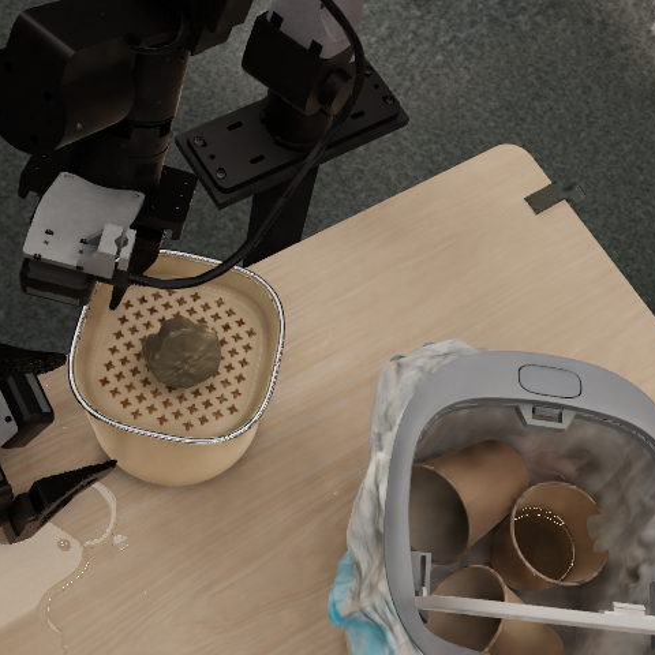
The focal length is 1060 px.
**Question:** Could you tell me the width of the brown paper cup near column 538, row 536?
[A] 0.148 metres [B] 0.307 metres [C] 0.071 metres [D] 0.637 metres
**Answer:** [C] 0.071 metres

